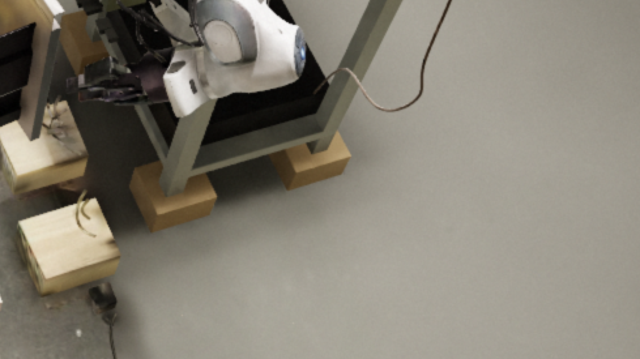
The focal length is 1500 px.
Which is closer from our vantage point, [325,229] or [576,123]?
[325,229]

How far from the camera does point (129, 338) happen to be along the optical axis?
3007 millimetres

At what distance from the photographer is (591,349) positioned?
10.793 feet

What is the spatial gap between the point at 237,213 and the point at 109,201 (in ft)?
0.91

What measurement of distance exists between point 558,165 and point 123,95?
1.61 m

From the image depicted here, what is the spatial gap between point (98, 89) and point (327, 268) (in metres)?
1.18

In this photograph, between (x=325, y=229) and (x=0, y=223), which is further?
(x=325, y=229)

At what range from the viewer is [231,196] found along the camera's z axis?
3243 millimetres

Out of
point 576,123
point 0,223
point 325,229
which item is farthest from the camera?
point 576,123

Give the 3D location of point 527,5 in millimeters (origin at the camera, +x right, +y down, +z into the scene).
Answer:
(510, -429, 3754)

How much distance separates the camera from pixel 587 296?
3.36 m

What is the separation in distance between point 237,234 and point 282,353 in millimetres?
284

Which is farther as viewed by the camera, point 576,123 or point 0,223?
point 576,123

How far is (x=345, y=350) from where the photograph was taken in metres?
3.13

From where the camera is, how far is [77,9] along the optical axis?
3388mm

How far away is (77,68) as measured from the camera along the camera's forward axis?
10.736ft

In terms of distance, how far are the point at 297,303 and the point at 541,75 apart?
3.013ft

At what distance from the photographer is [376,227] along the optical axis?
3.30 meters

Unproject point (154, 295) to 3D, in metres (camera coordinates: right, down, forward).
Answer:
(-0.339, 0.239, 3.072)

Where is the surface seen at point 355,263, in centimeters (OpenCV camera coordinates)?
(7.7, 18.0, 324.2)

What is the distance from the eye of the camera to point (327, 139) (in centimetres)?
322.3

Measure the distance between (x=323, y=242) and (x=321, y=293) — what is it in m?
0.12

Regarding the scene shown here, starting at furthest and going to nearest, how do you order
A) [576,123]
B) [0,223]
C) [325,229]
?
[576,123] → [325,229] → [0,223]
